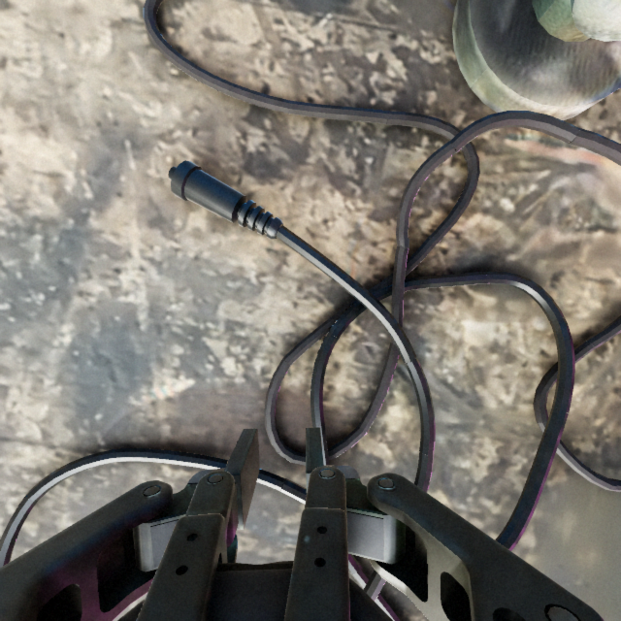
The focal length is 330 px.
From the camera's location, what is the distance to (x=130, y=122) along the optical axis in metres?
0.20

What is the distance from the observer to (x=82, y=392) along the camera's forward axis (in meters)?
0.21

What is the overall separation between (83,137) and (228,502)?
22.7cm

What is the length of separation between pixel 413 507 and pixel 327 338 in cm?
11.9

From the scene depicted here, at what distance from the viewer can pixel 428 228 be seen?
0.694ft

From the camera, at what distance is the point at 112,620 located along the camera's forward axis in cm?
8.8

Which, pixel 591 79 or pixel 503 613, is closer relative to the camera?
pixel 503 613

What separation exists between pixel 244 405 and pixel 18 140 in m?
0.22

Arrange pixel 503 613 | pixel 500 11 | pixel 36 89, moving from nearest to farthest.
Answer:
pixel 503 613
pixel 500 11
pixel 36 89

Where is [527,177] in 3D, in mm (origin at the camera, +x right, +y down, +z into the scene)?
(140, -86, 211)

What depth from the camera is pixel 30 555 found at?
0.256ft

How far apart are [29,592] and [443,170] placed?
0.824 feet

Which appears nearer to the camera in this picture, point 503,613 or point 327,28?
point 503,613

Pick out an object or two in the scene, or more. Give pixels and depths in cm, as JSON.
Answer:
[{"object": "black cable", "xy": [184, 184], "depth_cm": 18.6}]

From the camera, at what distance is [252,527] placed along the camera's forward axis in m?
0.22

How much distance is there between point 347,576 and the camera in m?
0.07

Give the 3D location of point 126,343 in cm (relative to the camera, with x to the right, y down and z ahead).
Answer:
(-11.9, 2.1, 21.1)

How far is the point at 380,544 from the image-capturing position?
0.10m
